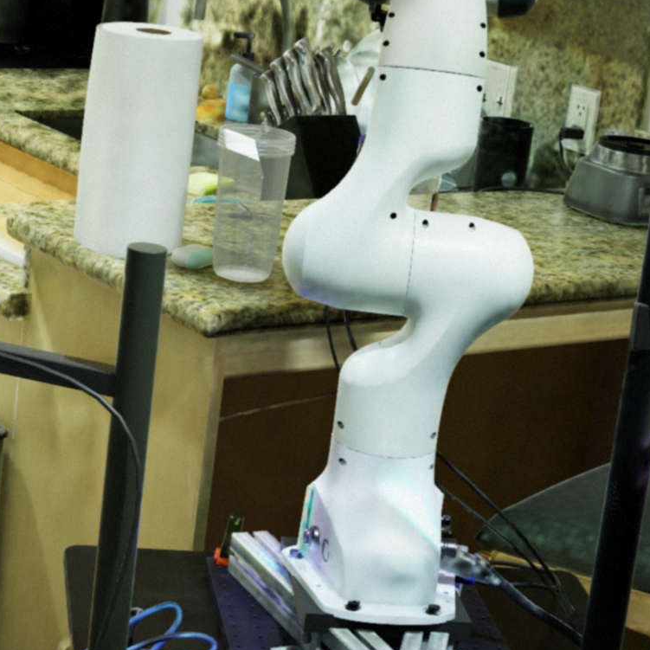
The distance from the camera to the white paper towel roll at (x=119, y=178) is 2.75m.
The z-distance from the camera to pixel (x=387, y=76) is 2.13m.
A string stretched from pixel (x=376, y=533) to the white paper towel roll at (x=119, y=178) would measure 0.79m.
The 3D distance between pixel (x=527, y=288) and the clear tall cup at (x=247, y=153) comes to 0.61m.
